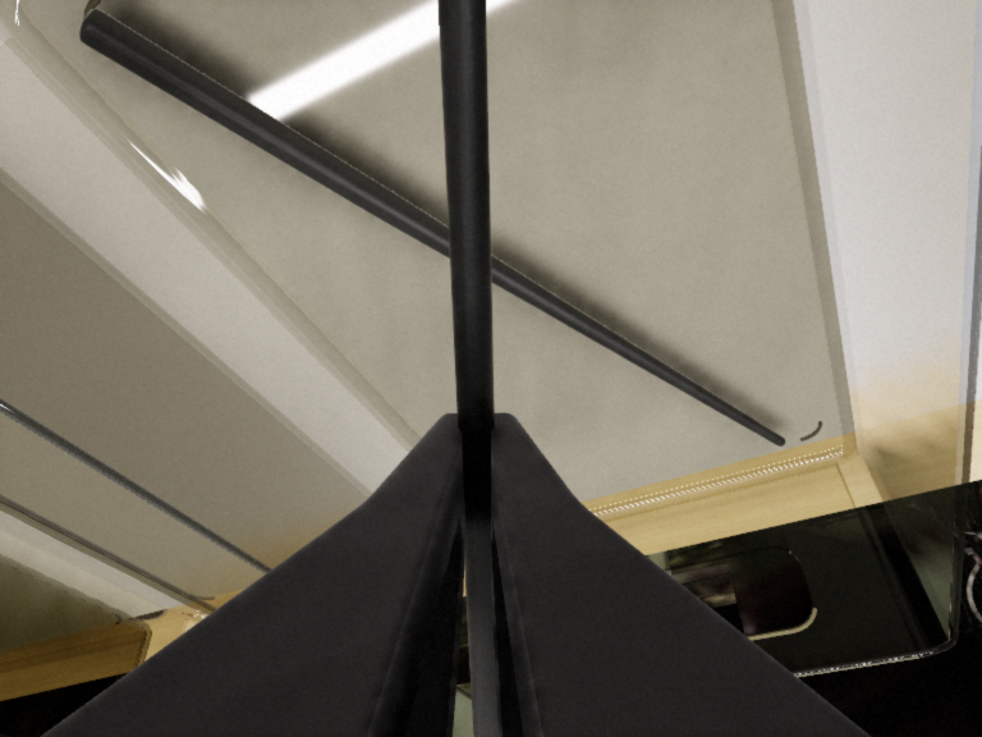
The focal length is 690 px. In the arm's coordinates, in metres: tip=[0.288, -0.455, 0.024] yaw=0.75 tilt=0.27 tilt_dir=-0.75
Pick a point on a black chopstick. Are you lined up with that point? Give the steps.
Black chopstick: at (214, 104)
Where the gripper would land: (476, 135)
Error right in the picture ≈ -0.056 m
Error up in the picture ≈ 0.011 m
Picture right, in the arm's axes = (cos(yaw), sin(yaw)) = (cos(0.75), sin(0.75)) = (0.732, 0.682)
Picture up, in the arm's axes = (-sin(yaw), cos(yaw)) = (-0.682, 0.732)
Move = error right * picture right + error up * picture up = -0.056 * (0.732, 0.682) + 0.011 * (-0.682, 0.732) = (-0.048, -0.030) m
Goal = tip + move = (0.288, -0.455) + (-0.048, -0.030) = (0.240, -0.485) m
Distance to move = sqrt((-0.048)^2 + (-0.030)^2) = 0.057 m
Lined up (within 0.02 m)? 0.057 >= 0.02, so no
